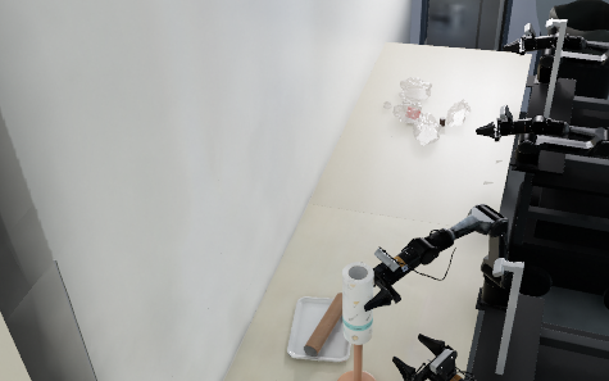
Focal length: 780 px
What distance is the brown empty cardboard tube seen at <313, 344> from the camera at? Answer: 8.0 feet.
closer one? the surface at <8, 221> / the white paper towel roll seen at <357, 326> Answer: The surface at <8, 221>.
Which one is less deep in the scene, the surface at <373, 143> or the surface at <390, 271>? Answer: The surface at <390, 271>.
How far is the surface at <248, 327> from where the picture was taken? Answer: 8.4 feet.
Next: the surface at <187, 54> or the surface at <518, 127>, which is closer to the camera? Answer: The surface at <187, 54>.
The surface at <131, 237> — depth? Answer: 5.5 feet.
